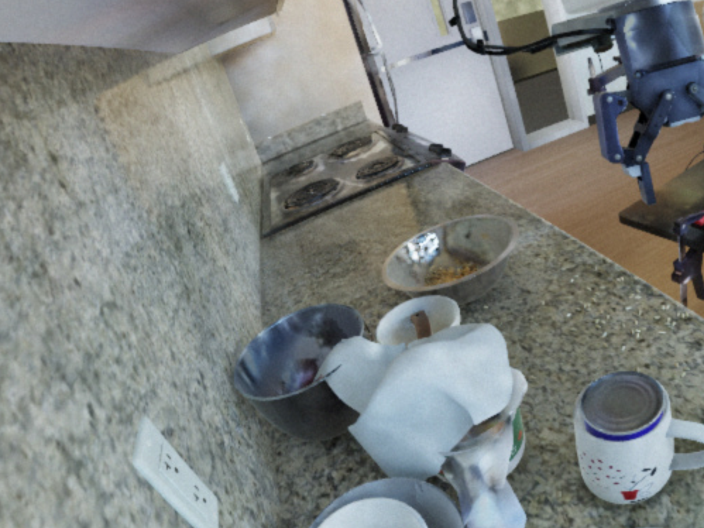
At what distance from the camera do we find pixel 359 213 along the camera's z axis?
4.547 ft

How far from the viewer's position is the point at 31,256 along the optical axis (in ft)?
1.07

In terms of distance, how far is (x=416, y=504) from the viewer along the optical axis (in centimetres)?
48.3

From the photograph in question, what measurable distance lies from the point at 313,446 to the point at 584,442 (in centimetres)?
38.9

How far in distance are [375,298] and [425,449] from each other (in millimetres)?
499

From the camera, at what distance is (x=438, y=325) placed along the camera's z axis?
0.76 metres

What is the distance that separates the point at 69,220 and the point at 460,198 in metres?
0.97

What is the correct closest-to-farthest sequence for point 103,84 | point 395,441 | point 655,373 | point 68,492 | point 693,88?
point 68,492, point 693,88, point 395,441, point 655,373, point 103,84

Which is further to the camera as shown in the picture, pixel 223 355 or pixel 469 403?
pixel 223 355

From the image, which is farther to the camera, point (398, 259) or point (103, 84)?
point (398, 259)

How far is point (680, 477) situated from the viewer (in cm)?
39.7

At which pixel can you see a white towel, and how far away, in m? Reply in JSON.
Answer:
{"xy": [412, 408], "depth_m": 0.460}

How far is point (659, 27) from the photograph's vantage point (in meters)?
0.30

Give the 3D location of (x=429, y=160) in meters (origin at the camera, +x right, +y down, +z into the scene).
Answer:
(0.233, -0.318, 1.531)

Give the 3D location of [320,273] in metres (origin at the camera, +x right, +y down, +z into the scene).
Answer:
(-0.070, 0.020, 1.147)

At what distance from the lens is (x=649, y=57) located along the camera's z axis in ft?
1.04

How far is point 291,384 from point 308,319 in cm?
10.3

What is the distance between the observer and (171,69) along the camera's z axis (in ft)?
3.59
